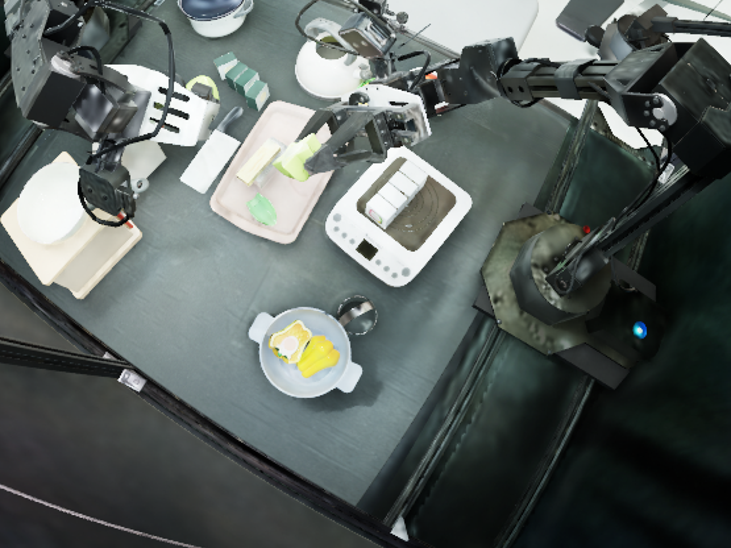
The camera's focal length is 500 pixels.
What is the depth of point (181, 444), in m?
0.545
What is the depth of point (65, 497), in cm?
26.1
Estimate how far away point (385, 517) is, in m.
0.623
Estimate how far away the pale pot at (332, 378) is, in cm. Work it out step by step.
Real size ≈ 12.1 cm
Edge pixels: (259, 358), (350, 346)
Size in the image = √((350 − 259)² + (358 − 346)²) = 92 px
Depth = focal length × real size ÷ size in the image = 500 × 12.1 ÷ 92 = 65.8 cm
